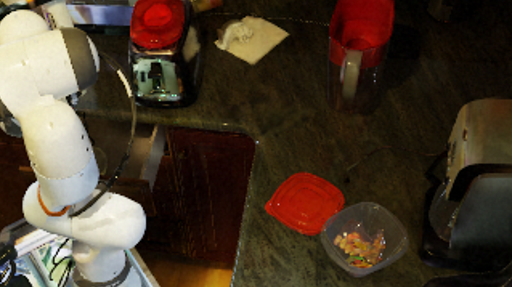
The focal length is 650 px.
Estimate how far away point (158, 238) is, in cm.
237.7
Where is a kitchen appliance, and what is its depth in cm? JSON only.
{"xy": [162, 69], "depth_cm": 167.1}
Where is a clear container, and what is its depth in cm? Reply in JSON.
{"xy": [363, 212], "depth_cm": 146.8}
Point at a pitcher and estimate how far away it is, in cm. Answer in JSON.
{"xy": [357, 68], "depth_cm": 147.5}
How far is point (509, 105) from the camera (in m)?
1.21
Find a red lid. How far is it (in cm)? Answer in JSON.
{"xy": [307, 196], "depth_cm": 157.0}
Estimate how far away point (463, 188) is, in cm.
123.0
